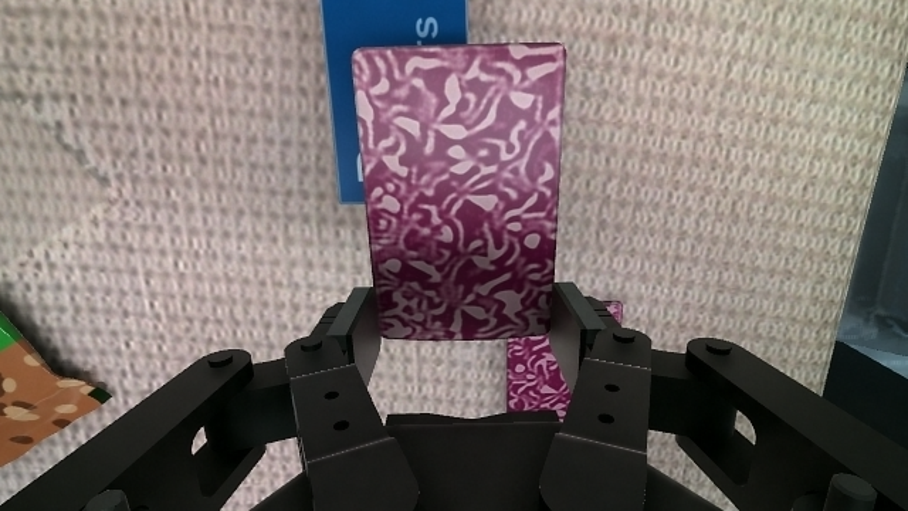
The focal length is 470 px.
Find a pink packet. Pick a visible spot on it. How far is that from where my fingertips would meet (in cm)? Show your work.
Where the fingertips would meet: pixel (464, 315), depth ≈ 15.2 cm
Pink packet: pixel (457, 125), depth ≈ 12.8 cm
Ahead = object depth − fingertip depth = 12.8 − 15.2 = -2.4 cm
Right of the fingertips ≈ -0.2 cm
Down from the fingertips ≈ -5.4 cm
Total distance = √(ahead² + right² + down²) = √((-2.4)² + (-0.2)² + (-5.4)²) = 5.9 cm
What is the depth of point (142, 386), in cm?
25.0
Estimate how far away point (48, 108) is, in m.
0.213
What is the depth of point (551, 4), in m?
0.200
